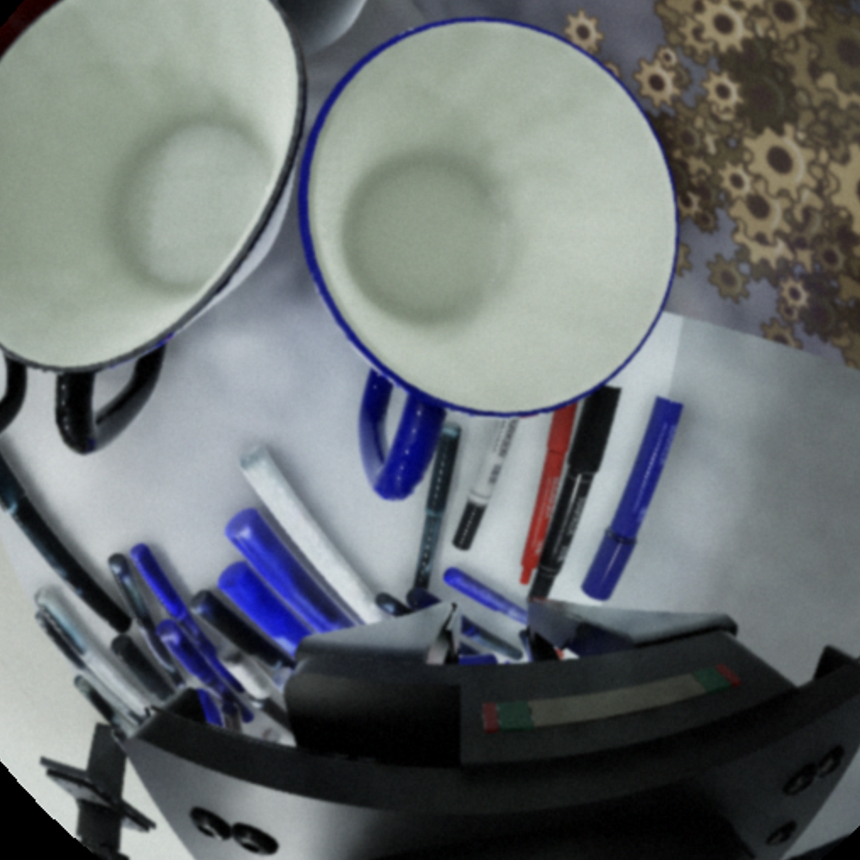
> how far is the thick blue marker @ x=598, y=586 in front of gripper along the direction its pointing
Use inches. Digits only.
4.5
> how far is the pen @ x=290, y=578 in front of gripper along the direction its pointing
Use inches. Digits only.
1.5
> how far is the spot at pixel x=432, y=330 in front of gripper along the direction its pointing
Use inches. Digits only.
0.9
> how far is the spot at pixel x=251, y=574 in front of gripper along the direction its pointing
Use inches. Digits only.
1.5
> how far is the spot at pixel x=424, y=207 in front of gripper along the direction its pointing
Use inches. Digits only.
0.7
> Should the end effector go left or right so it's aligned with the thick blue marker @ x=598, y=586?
right
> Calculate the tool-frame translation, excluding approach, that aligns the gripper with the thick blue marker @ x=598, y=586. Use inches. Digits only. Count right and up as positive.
[3.1, -1.6]
